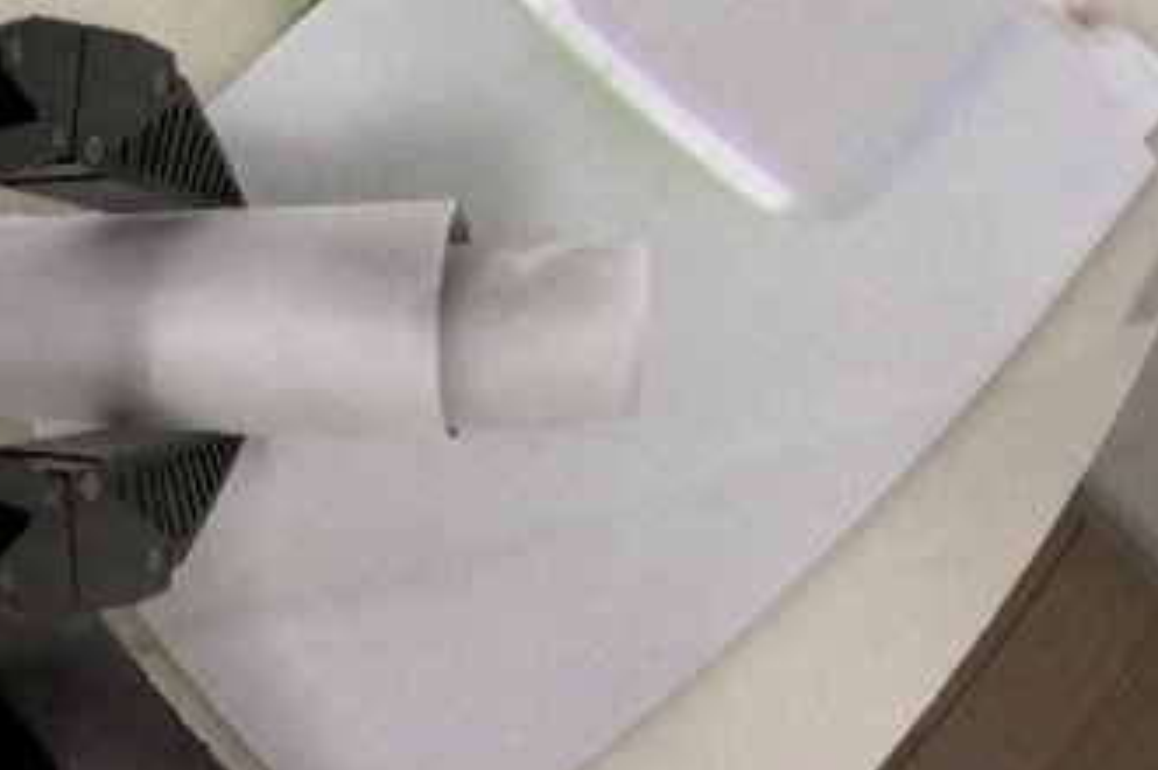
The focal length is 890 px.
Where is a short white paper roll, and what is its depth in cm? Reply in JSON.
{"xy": [323, 306], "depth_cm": 15.8}
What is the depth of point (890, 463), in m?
0.25
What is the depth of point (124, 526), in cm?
14.3
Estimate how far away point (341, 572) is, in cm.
26.0
